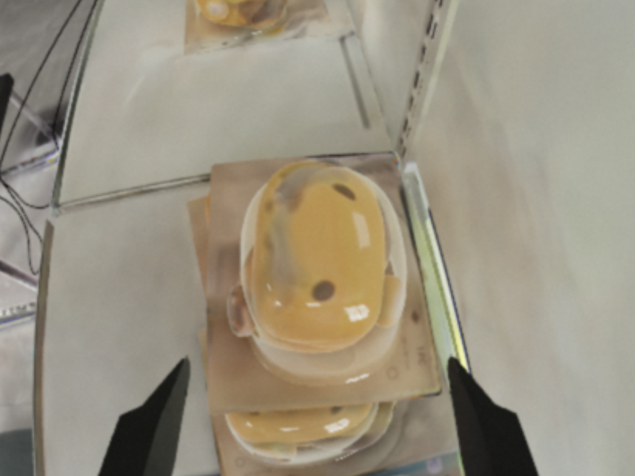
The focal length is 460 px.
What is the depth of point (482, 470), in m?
0.111
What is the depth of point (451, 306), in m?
0.332
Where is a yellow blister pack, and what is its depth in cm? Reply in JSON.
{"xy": [241, 19], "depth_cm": 41.3}
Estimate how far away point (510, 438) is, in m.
0.113
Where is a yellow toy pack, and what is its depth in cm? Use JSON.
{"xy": [312, 251], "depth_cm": 18.8}
